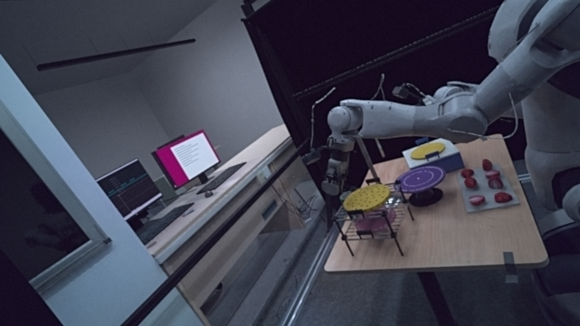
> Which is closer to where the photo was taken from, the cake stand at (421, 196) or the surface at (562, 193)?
surface at (562, 193)
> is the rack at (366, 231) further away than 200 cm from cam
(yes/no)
no
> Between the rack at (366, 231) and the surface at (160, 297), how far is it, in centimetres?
84.9
